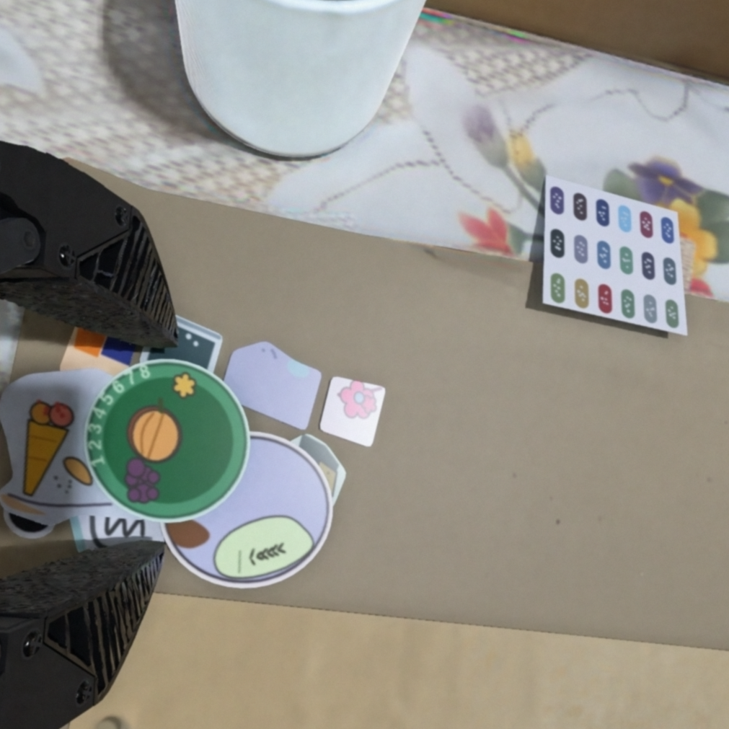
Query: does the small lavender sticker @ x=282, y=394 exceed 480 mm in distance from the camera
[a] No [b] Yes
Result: a
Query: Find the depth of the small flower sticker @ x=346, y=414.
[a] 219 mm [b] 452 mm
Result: a
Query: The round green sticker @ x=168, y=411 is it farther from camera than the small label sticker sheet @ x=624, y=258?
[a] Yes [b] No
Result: b
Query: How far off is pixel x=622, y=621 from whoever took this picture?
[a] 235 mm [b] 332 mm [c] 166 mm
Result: a
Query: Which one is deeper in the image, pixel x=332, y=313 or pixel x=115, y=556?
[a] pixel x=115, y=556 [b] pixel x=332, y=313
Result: b
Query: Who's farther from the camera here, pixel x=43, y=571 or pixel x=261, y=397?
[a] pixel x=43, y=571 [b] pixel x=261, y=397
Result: b
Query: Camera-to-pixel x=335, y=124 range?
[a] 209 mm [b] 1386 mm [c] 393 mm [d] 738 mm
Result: a
